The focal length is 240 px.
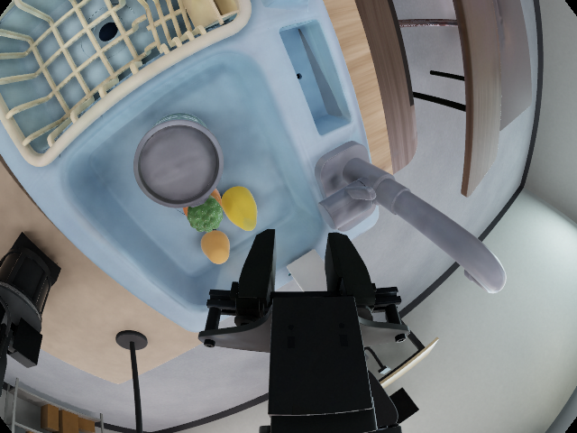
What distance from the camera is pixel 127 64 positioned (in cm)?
13.4

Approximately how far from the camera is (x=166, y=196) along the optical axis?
163 mm

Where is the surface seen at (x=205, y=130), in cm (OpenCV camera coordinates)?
(-5.5, -5.7, 14.8)

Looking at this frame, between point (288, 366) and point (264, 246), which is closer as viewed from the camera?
point (288, 366)

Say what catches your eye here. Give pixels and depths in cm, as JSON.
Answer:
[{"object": "gray toy faucet knob", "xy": [359, 202], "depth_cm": 17.2}, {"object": "gray toy faucet spout", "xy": [399, 203], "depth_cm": 15.5}, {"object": "orange yellow toy food", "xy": [220, 250], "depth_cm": 23.5}, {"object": "yellow dish rack", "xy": [196, 13], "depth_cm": 11.7}]

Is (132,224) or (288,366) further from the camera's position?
(132,224)

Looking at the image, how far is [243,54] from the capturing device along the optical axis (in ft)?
0.45

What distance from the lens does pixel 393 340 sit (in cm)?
10.1

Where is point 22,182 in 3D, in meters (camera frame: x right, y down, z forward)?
(-0.198, -0.025, 0.099)

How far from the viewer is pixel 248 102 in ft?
0.64

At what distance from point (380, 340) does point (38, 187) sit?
0.794ft

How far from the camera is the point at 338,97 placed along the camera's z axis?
0.19 m

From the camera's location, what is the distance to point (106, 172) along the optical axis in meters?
0.18

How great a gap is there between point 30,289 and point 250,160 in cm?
32.5

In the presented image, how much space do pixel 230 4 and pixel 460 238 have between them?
208 millimetres

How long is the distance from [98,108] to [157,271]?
0.16 metres

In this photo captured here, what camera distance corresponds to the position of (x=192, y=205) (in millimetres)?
171

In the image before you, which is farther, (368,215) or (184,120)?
(368,215)
